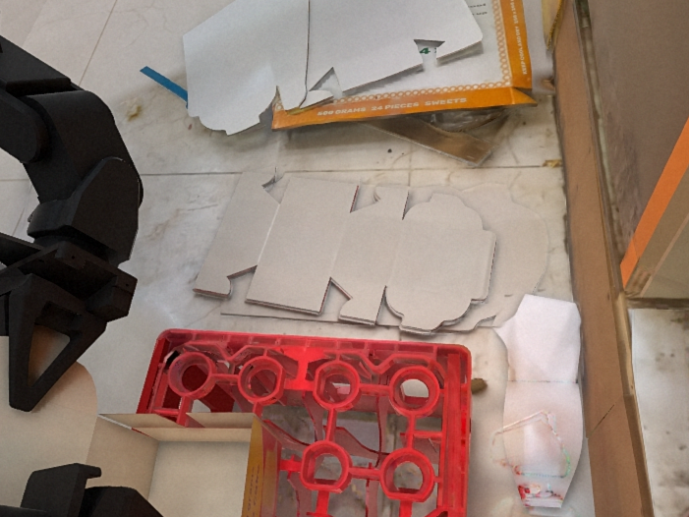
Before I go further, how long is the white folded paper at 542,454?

The object referred to as the white folded paper at 542,454 is roughly 235 millimeters long.

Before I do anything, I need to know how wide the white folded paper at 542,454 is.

The white folded paper at 542,454 measures 80 millimeters across.

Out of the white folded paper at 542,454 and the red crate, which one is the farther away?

In this photo, of the white folded paper at 542,454 and the red crate, the more distant one is the white folded paper.

